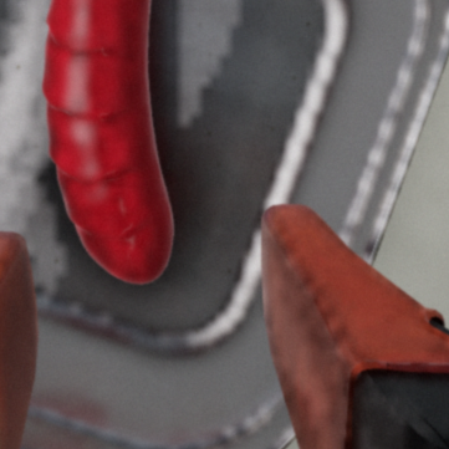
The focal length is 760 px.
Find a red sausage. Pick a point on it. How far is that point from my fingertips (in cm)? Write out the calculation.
Where the fingertips would meet: at (147, 267), depth ~ 12.5 cm
Red sausage: at (110, 29), depth ~ 19.3 cm
Forward = object depth - fingertip depth = 19.3 - 12.5 = 6.8 cm
Right of the fingertips ~ -1.1 cm
Down from the fingertips ~ -4.8 cm
Straight-line distance = sqrt(forward**2 + right**2 + down**2) = sqrt(6.8**2 + (-1.1)**2 + (-4.8)**2) = 8.4 cm
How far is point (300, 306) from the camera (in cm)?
9.8
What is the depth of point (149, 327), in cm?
22.3
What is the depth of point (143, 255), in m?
0.197
